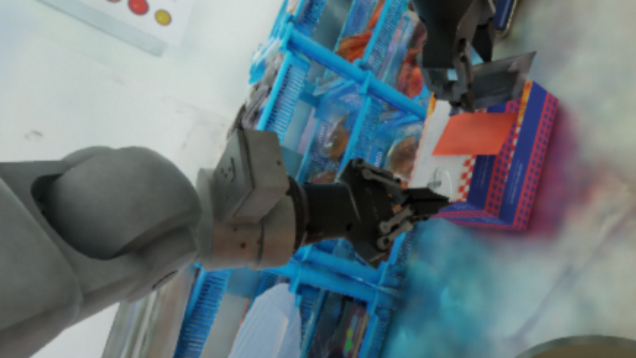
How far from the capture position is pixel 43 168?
0.676ft

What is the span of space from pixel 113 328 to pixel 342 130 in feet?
1.691

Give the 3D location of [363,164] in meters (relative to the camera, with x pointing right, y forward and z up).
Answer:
(0.042, 0.333, 0.013)

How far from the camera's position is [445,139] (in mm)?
458

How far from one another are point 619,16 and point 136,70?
28.98 inches

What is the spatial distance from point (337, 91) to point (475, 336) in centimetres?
44.0

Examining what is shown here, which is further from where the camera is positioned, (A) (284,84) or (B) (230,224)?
(A) (284,84)

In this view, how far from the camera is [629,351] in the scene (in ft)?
0.857

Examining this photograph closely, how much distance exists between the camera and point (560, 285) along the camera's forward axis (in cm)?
37.5

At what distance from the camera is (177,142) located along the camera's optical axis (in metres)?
0.640

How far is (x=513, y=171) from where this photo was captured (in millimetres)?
430

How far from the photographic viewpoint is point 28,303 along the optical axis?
0.138 meters

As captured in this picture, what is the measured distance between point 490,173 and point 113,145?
561 millimetres

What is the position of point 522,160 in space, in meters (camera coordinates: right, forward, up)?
(0.247, 0.437, 0.022)

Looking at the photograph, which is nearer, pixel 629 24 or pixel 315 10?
pixel 629 24

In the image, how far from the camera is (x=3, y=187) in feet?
0.549

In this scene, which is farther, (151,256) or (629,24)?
(629,24)
